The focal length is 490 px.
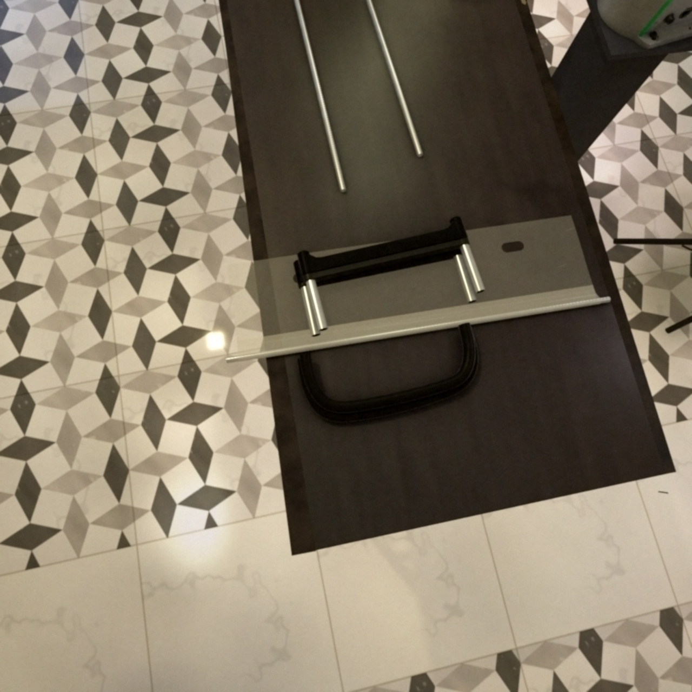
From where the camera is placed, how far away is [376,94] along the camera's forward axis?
2.863 feet

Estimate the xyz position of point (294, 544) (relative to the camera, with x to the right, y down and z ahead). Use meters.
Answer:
(-0.073, 0.281, 0.687)

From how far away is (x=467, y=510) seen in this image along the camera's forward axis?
709 millimetres

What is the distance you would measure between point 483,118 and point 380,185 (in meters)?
0.23

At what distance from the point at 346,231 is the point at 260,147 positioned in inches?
8.40

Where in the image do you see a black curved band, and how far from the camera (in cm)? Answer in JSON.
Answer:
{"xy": [347, 408], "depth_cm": 70.7}

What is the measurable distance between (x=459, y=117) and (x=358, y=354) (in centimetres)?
47.3

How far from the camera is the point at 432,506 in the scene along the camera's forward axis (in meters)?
0.71

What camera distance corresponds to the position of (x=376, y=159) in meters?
0.84

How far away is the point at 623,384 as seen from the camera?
2.512 ft

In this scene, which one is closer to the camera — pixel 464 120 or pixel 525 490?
pixel 525 490

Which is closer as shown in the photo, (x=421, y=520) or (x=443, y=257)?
(x=421, y=520)

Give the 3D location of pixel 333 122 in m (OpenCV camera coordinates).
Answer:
(-0.021, -0.393, 0.855)

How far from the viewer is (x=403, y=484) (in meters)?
0.71

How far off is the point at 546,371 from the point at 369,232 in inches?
14.23

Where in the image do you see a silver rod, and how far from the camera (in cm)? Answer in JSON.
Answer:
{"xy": [410, 120], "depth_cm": 85.2}

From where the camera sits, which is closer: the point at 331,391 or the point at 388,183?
the point at 331,391

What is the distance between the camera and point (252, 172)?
0.82 metres

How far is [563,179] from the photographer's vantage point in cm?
84.9
